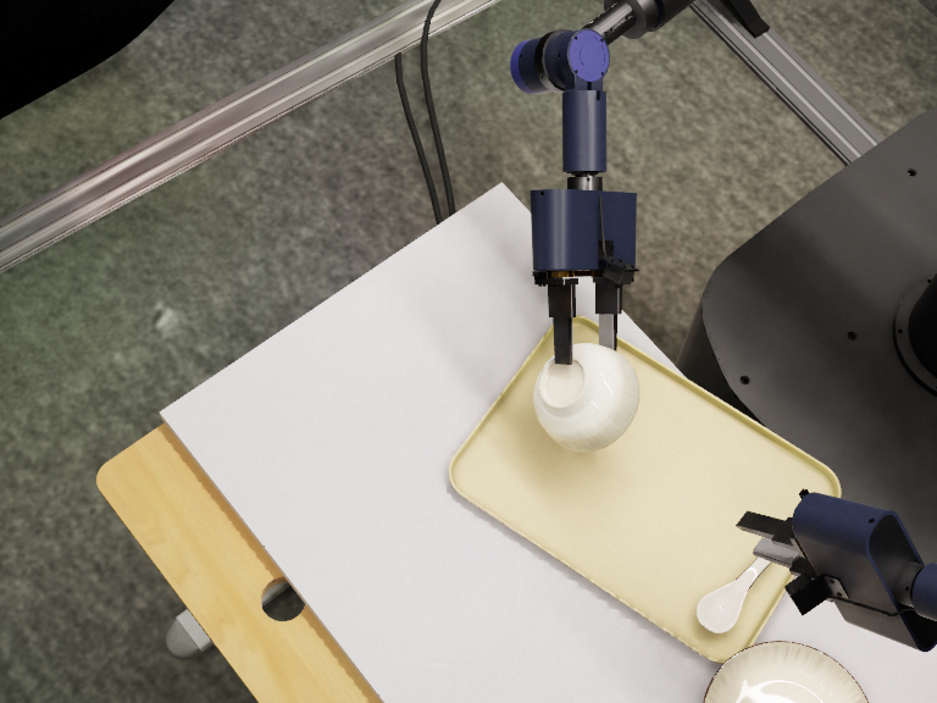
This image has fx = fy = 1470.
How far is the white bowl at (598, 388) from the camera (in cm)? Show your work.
Actual size ~ 11.5 cm
Opposite edges: (549, 434), (625, 357)
Apparent size = sqrt((625 - 549)**2 + (434 - 357)**2) = 108 px
Distance = focal length * actual size / apparent size = 1470 * 11.5 / 108 = 156.5 cm
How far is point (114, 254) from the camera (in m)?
2.412
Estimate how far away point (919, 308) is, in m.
1.892
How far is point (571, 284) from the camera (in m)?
1.512
